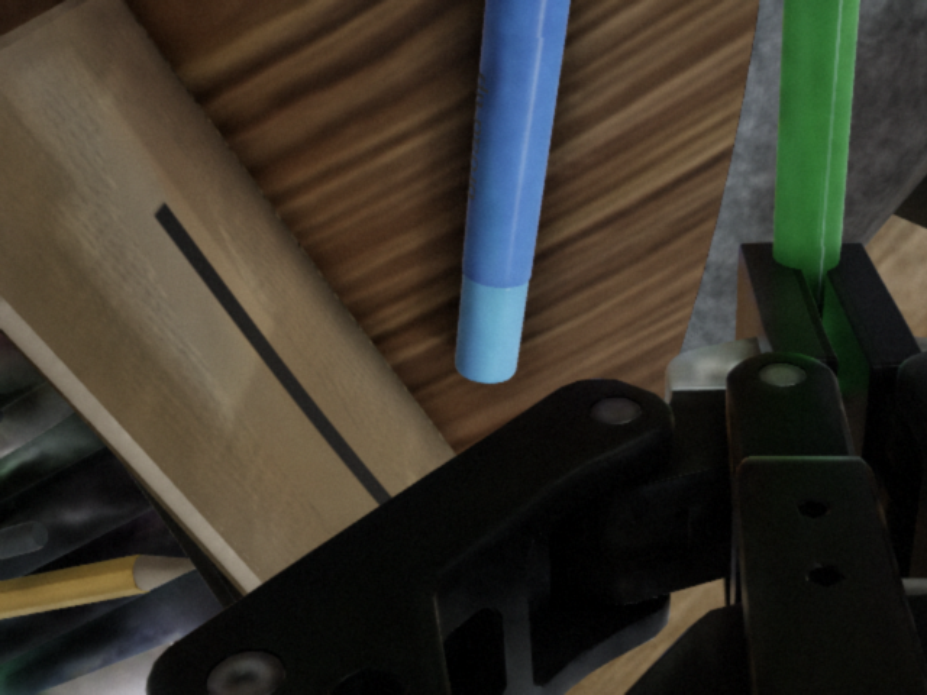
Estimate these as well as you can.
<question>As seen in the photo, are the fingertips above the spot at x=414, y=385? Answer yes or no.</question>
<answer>yes</answer>
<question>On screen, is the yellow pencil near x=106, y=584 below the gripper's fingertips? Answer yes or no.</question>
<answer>yes</answer>
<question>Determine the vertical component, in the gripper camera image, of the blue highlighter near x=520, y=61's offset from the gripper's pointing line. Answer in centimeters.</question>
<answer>up 1.4 centimeters</answer>
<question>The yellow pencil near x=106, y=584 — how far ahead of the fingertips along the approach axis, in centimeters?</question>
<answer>4.0 centimeters</answer>
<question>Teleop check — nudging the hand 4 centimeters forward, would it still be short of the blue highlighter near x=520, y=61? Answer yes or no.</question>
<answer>yes</answer>
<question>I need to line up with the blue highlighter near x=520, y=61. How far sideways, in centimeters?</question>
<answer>left 4.3 centimeters</answer>
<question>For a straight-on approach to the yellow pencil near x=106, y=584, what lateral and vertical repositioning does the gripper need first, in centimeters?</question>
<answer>left 12.9 centimeters, down 8.4 centimeters</answer>
